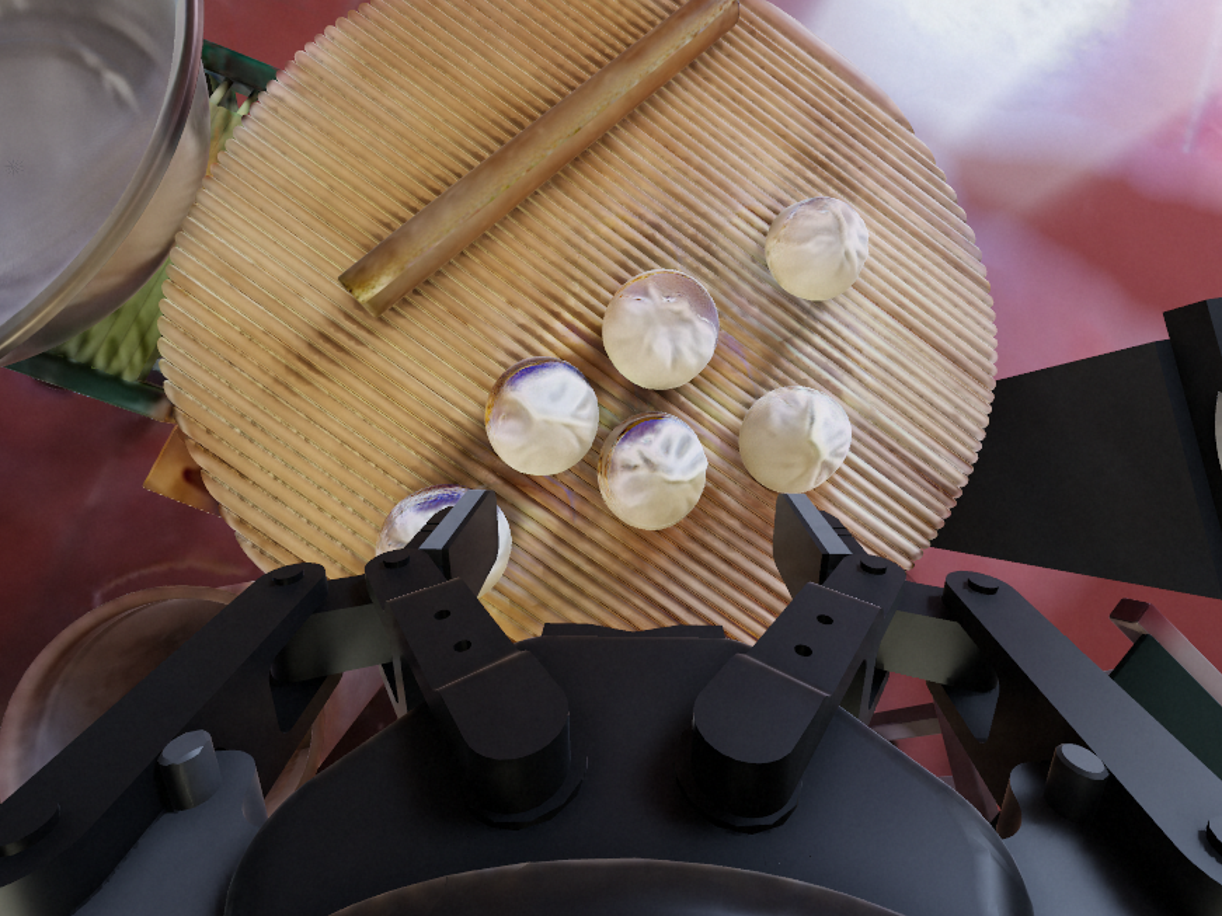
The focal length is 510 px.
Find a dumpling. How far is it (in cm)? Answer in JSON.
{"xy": [821, 257], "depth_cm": 29.1}
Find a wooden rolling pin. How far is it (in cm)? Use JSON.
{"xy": [678, 48], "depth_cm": 31.6}
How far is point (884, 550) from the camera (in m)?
0.32
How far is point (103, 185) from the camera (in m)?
0.32
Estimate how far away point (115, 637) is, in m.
0.40
